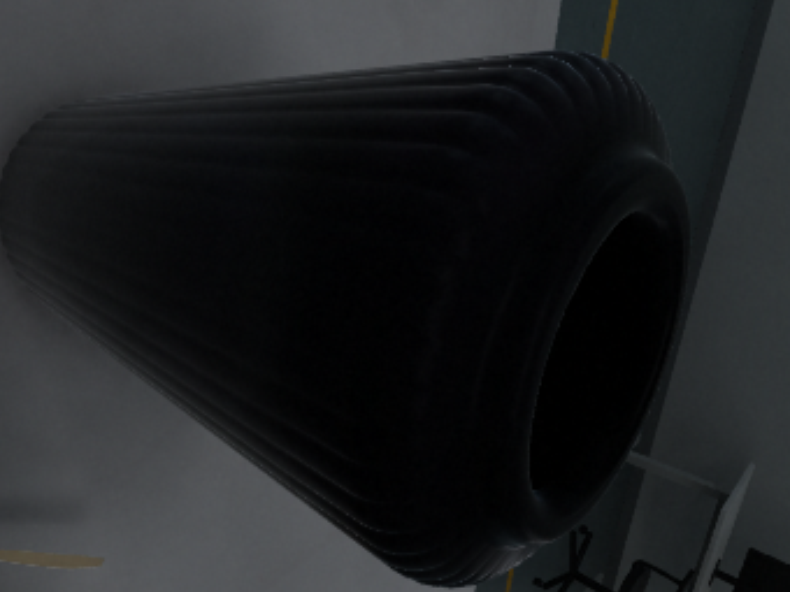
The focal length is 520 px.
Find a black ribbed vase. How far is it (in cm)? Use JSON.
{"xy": [256, 254], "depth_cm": 7.5}
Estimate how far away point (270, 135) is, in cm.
8.4
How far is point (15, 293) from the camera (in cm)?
19.0
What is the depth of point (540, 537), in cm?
8.3
